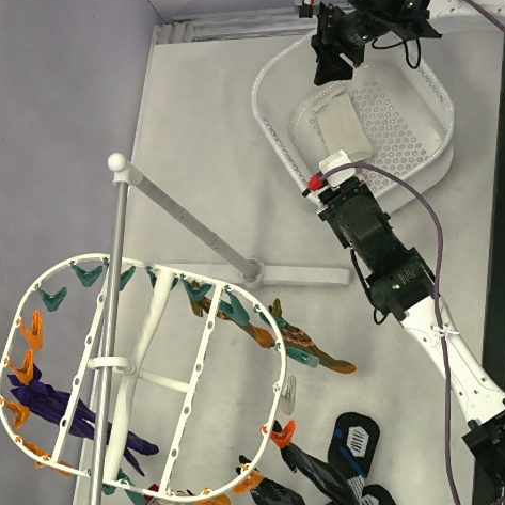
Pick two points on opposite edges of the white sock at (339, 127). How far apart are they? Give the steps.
Physical size ≈ 7.4 cm
Edges: (322, 135), (359, 119)
Apparent size = √((359 - 322)² + (135 - 119)²) = 40 px
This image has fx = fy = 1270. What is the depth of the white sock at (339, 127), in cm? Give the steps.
Distance = focal length × physical size / apparent size = 1270 × 7.4 / 40 = 234.9 cm
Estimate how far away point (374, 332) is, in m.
2.168
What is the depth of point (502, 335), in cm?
209.6
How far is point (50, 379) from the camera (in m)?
2.207
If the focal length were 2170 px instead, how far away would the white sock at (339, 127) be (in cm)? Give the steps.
Distance = focal length × physical size / apparent size = 2170 × 7.4 / 40 = 401.4 cm
